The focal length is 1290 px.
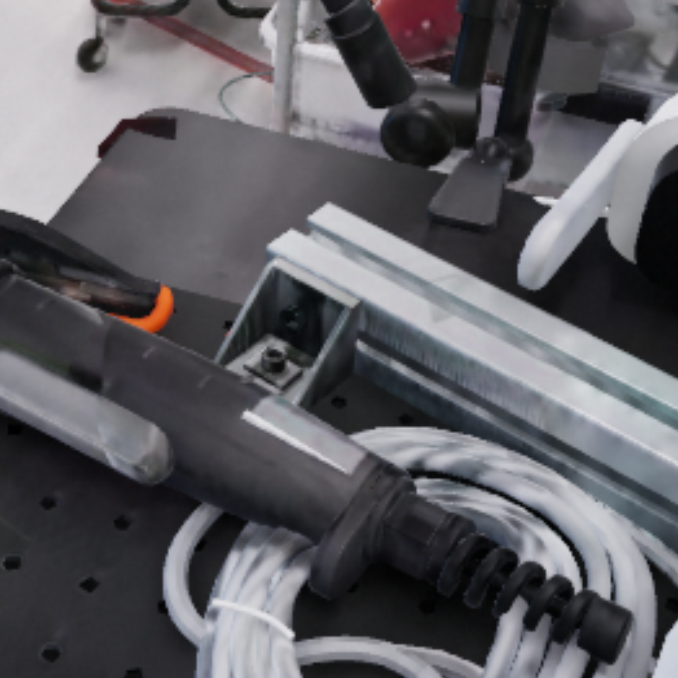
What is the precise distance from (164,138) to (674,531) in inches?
12.19

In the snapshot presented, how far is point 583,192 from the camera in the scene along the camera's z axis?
493 mm

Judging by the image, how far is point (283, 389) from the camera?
18.61 inches

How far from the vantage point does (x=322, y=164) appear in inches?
23.89

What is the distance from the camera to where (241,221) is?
56.9 centimetres

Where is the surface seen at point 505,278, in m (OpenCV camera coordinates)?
(0.072, -0.026, 0.554)

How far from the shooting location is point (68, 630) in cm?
39.7

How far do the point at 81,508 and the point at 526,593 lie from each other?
0.147 meters

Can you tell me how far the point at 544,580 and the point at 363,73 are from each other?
28.1cm

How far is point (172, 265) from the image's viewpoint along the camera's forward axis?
54.3cm

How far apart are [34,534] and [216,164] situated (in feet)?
0.757

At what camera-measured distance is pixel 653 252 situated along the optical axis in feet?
1.714

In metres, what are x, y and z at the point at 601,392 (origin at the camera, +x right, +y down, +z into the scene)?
(0.089, 0.018, 0.437)

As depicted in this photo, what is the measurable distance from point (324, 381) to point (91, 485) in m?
0.089

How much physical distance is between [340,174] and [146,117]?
0.100m

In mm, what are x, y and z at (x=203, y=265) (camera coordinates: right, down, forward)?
(-57, -31, 545)

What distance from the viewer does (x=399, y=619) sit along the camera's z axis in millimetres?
408

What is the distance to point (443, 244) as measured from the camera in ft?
1.865
